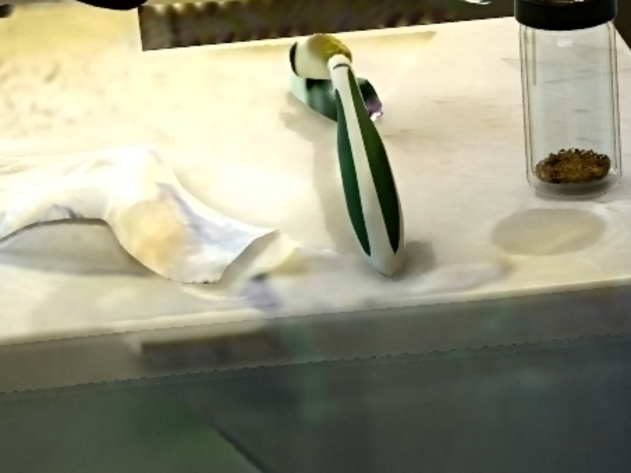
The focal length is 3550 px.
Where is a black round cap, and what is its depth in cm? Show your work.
Pixel: (548, 7)
Endpoints: (513, 0), (616, 0)
Apparent span = 616 − 513 = 103 px
Real span ≈ 5.0 cm
Depth = focal length × real span ÷ apparent span = 3550 × 5.0 ÷ 103 = 172.3 cm
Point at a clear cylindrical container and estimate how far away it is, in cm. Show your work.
Pixel: (555, 156)
Endpoints: (567, 30), (574, 197)
Apparent span = √((574 − 567)² + (197 − 30)²) = 167 px
Real span ≈ 8.6 cm
Depth = focal length × real span ÷ apparent span = 3550 × 8.6 ÷ 167 = 182.8 cm
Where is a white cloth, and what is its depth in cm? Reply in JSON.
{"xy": [32, 187], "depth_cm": 179.4}
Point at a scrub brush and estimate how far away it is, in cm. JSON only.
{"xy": [315, 86], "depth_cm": 189.9}
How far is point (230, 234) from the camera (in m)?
1.74
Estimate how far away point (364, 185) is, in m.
1.72
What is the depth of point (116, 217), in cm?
176.1
